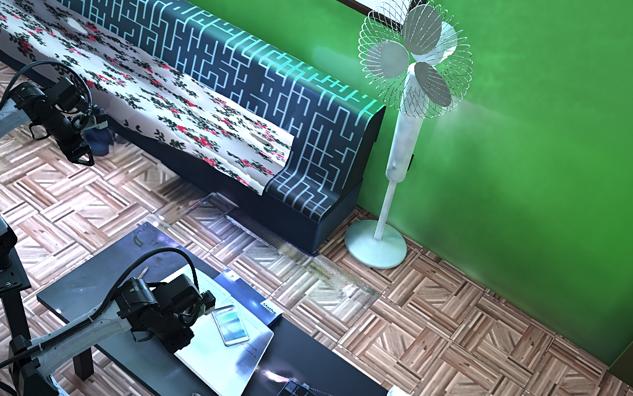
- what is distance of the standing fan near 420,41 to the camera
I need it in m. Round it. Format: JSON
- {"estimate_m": 2.0}
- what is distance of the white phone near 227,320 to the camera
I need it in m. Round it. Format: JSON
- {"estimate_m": 1.9}
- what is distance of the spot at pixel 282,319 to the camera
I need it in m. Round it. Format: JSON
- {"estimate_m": 2.0}
